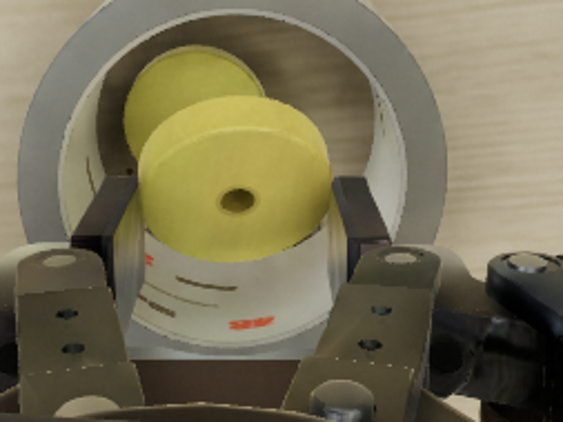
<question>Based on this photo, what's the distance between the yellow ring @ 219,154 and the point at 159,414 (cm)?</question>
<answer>Around 11.8 cm, point to point.</answer>
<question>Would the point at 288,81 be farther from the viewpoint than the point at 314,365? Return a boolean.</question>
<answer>True</answer>
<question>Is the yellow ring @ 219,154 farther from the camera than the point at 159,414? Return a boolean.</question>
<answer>True</answer>
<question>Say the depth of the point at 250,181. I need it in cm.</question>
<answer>It's roughly 18.7 cm from the lens.</answer>
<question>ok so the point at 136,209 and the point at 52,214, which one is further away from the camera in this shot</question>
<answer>The farther one is the point at 52,214.</answer>
